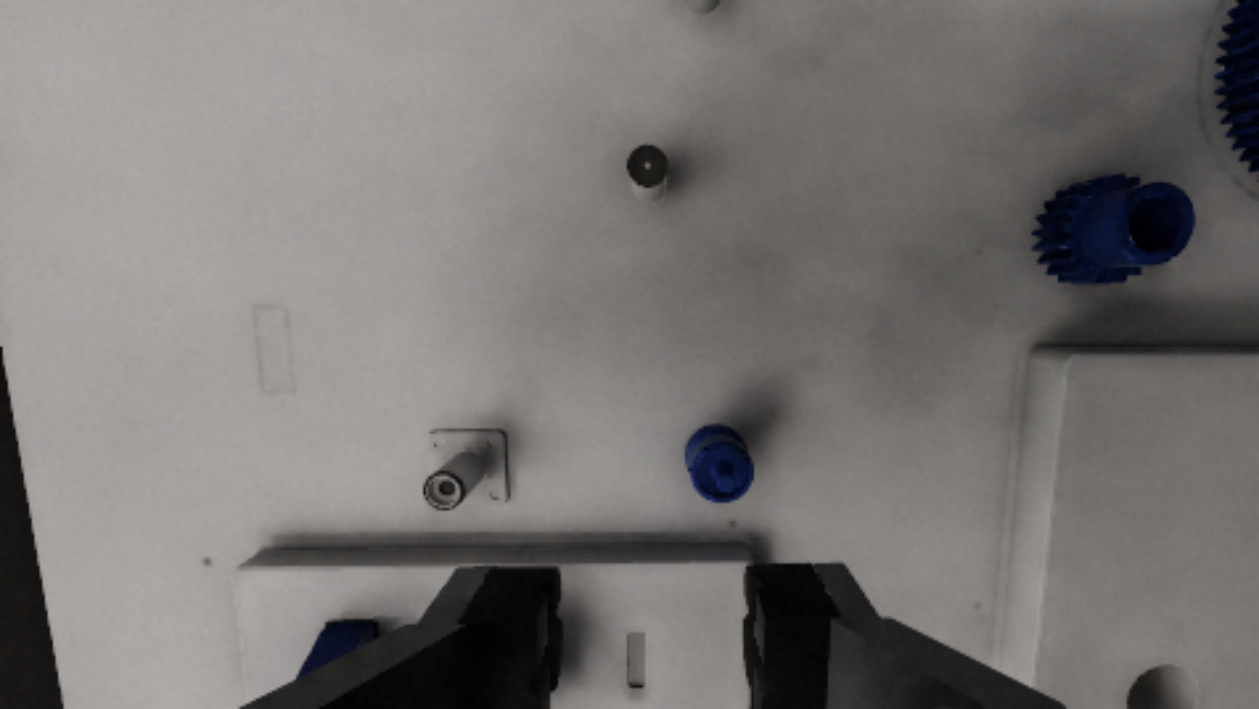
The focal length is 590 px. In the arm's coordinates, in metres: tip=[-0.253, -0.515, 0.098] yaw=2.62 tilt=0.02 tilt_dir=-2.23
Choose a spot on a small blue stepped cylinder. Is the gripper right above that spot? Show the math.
Small blue stepped cylinder: pixel (723, 472)
Spot straight below the gripper: (654, 495)
Offset right in the picture ≈ 0.014 m
Offset up in the picture ≈ 0.012 m
Picture right, in the arm's axes = (cos(yaw), sin(yaw)) = (cos(2.62), sin(2.62)) = (-0.867, 0.498)
Picture up, in the arm's axes = (-sin(yaw), cos(yaw)) = (-0.498, -0.867)
Move = offset right × picture right + offset up × picture up = 0.014 × (-0.867, 0.498) + 0.012 × (-0.498, -0.867) = (-0.018, -0.003) m
Goal = tip + move = (-0.253, -0.515) + (-0.018, -0.003) = (-0.271, -0.518) m
Distance to move = √((-0.018)² + (-0.003)²) = 0.018 m
Lined up (within 0.02 m)? 0.018 < 0.02, so yes
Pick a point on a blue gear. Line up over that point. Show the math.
Blue gear: pixel (1106, 231)
Spot straight below the gripper: (654, 495)
Offset right in the picture ≈ 0.089 m
Offset up in the picture ≈ 0.060 m
Picture right, in the arm's axes = (cos(yaw), sin(yaw)) = (cos(2.62), sin(2.62)) = (-0.867, 0.498)
Picture up, in the arm's axes = (-sin(yaw), cos(yaw)) = (-0.498, -0.867)
Move = offset right × picture right + offset up × picture up = 0.089 × (-0.867, 0.498) + 0.060 × (-0.498, -0.867) = (-0.107, -0.008) m
Goal = tip + move = (-0.253, -0.515) + (-0.107, -0.008) = (-0.360, -0.523) m
Distance to move = √((-0.107)² + (-0.008)²) = 0.107 m
Lined up before moving (within 0.02 m)? 0.107 ≥ 0.02, so no
